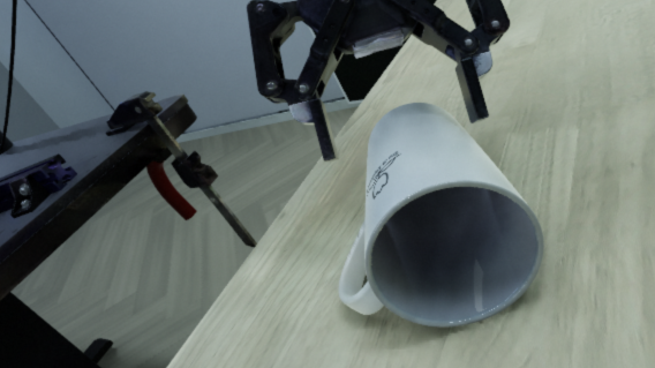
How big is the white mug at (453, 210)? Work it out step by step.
Actual size ≈ 10.3 cm
Endpoints: (429, 326), (469, 134)
Size in pixels = sqrt((469 - 429)^2 + (326 - 134)^2) = 196 px
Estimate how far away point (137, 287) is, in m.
1.808
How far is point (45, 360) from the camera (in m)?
0.496
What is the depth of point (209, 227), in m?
1.960
